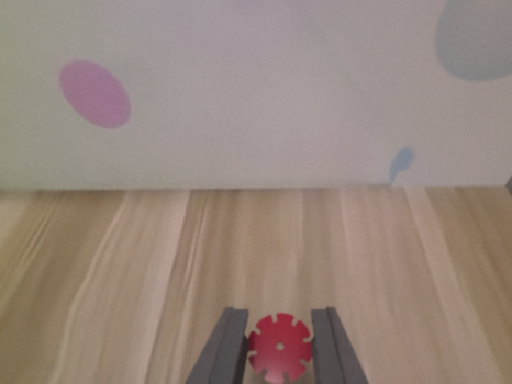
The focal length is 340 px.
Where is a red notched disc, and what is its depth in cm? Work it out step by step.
Location: (284, 364)
Opposite edges: (248, 348), (310, 348)
Apparent span = 310 − 248 = 62 px
True span ≈ 3.0 cm
Distance from the camera = focal length × true span / apparent span = 340 × 3.0 / 62 = 16.5 cm
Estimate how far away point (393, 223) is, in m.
0.30
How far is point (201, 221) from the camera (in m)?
0.30
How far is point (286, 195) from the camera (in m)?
0.32
